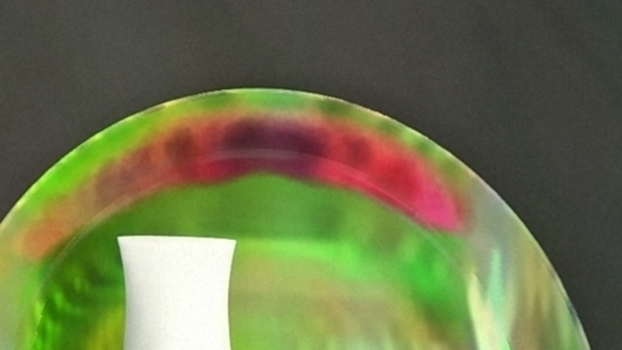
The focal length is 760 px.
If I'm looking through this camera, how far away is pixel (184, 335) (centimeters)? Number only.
18.0

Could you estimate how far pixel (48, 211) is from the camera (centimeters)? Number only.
22.1

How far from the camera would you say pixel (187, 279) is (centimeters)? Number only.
19.4

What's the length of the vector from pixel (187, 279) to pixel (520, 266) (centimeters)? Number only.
10.5

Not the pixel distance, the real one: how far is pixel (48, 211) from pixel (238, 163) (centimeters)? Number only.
6.3

